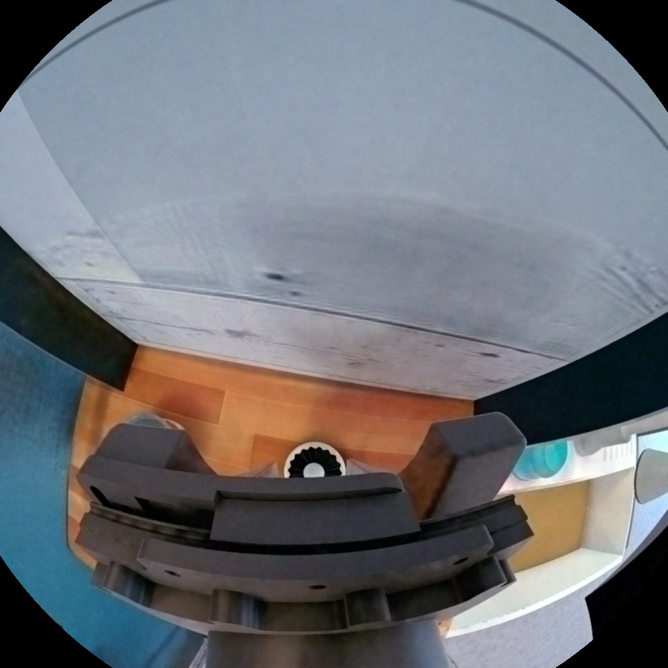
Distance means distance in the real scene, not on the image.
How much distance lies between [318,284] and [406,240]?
3.7 cm

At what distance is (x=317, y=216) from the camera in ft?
0.21

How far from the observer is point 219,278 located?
0.10 metres

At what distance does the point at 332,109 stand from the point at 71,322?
0.20m

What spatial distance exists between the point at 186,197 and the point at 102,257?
6.8 cm

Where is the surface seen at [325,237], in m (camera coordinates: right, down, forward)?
(-0.002, -0.026, 0.072)

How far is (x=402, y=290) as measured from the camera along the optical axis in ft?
0.30

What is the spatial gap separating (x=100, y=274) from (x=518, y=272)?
177 mm

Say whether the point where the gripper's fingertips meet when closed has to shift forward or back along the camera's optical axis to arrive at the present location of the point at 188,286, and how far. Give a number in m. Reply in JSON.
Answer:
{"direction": "back", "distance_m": 0.040}

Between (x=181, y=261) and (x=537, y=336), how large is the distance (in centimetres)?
15.1

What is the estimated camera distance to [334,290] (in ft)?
0.32

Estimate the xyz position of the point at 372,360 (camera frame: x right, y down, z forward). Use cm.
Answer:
(2.3, 1.6, 16.2)

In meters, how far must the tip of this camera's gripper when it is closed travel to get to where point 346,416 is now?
0.07

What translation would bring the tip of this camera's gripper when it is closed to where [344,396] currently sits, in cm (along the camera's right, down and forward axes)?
(2.1, -2.7, 7.1)

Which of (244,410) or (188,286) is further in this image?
(244,410)

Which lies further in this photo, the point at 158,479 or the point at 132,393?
the point at 132,393

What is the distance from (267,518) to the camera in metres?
0.03

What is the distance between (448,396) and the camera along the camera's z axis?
22.4cm

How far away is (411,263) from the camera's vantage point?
3.02 inches

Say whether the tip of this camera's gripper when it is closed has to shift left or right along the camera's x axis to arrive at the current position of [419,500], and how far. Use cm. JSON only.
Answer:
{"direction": "right", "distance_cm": 3.3}

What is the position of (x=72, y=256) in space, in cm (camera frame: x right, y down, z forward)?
(-12.6, -3.8, 8.7)

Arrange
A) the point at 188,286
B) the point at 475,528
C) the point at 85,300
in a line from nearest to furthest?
the point at 475,528
the point at 188,286
the point at 85,300

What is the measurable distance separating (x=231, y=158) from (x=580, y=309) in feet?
0.40

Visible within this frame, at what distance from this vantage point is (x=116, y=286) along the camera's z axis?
0.11 m

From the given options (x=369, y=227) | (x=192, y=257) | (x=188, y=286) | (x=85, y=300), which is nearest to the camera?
(x=369, y=227)

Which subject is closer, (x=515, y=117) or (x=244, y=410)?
(x=515, y=117)

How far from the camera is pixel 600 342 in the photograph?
0.09m
